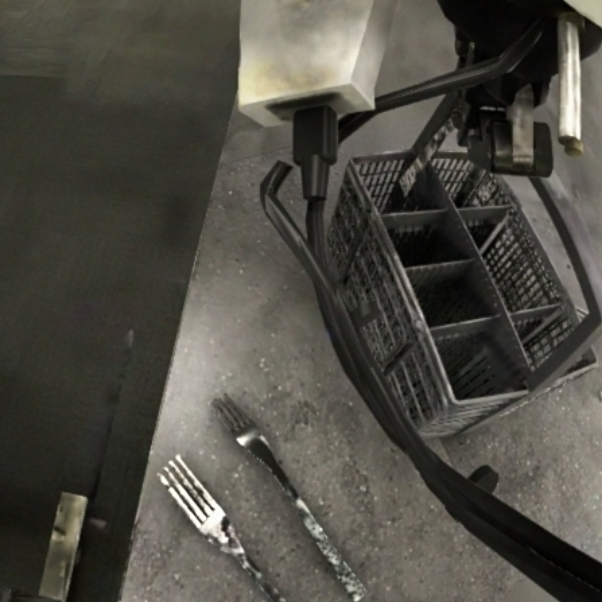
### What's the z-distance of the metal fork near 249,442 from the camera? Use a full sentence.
Looking through the camera, the metal fork near 249,442 is about 39.6 cm away.

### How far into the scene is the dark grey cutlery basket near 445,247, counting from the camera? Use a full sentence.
The distance from the camera to the dark grey cutlery basket near 445,247 is 44.7 cm.

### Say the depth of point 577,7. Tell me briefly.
The scene depth at point 577,7 is 11.9 cm.

